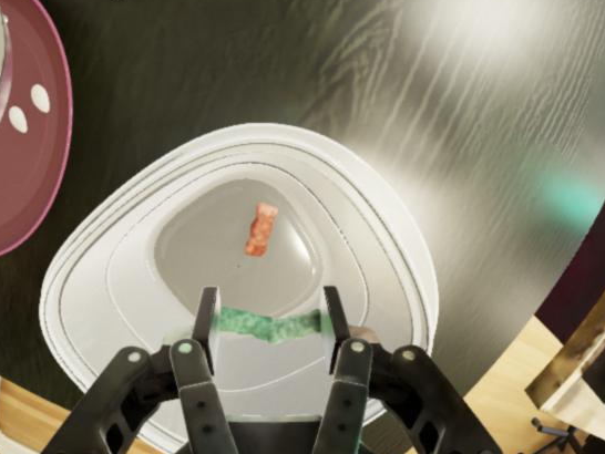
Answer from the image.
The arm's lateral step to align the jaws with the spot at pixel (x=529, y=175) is 7.2 inches right.
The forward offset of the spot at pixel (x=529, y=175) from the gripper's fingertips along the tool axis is 2.5 inches.
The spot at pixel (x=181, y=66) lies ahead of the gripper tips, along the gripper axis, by 2.5 inches.
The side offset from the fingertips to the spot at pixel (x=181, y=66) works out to 1.8 inches left.
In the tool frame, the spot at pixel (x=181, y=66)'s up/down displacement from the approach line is 4.1 inches up.
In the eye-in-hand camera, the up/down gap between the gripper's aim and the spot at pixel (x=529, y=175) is 2.0 inches up.
